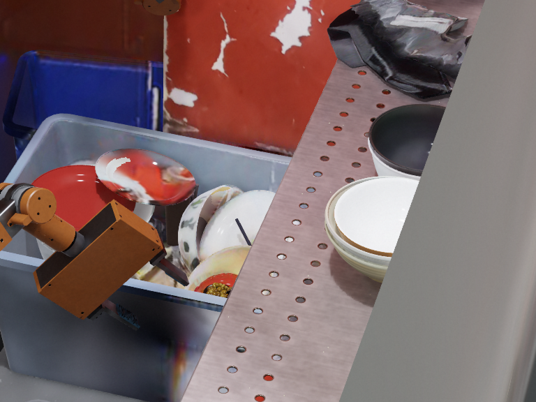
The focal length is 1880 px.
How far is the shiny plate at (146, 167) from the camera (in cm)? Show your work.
Actual span ≈ 17.8 cm
Edge pixels: (95, 164), (195, 189)
Apparent span = √((195 − 95)² + (189 − 164)²) = 103 px
Distance = focal length × actual span / apparent span = 1880 × 17.8 / 103 = 324.9 cm
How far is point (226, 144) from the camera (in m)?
3.316
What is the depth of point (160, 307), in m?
3.043
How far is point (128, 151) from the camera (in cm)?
332.5
